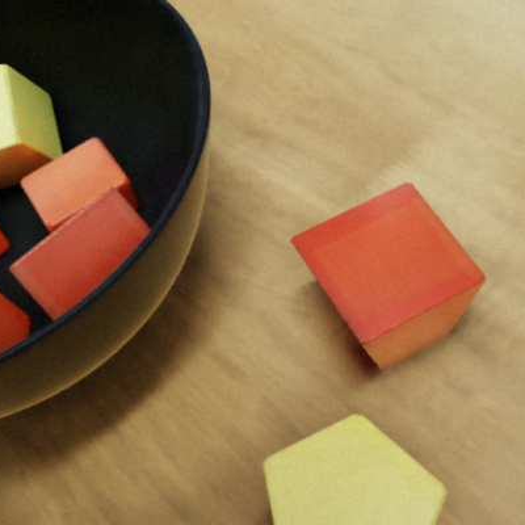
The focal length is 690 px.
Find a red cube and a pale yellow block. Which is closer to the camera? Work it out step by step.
Red cube: at (432, 280), depth ≈ 19.1 cm
Pale yellow block: at (1, 122), depth ≈ 24.1 cm
Comparison: 19.1 < 24.1
Answer: red cube
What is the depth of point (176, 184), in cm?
24.2
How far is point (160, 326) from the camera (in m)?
0.23
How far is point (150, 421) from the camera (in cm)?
21.2
